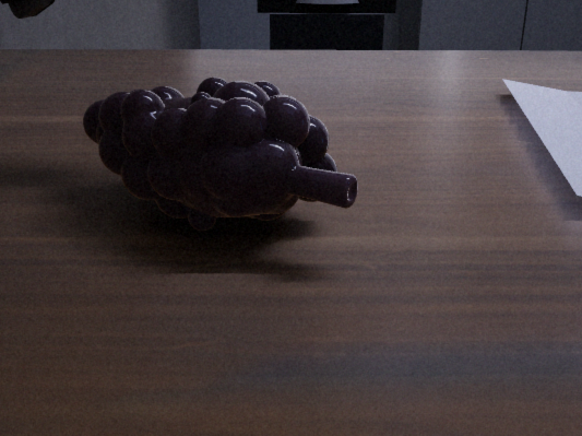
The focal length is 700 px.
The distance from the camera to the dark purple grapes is 10.3 inches.
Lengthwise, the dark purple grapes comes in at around 3.8 inches.
